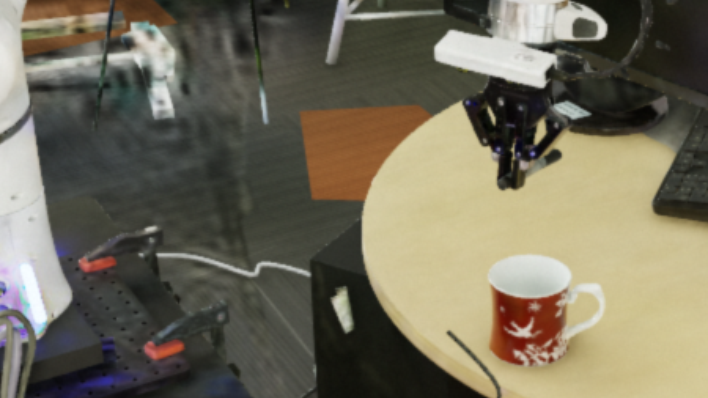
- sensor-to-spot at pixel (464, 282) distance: 2.29 metres
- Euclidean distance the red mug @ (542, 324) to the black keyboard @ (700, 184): 0.44 metres
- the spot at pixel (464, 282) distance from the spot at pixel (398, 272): 0.08 metres
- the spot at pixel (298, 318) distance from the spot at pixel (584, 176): 1.18 metres
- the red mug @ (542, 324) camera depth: 2.10 metres
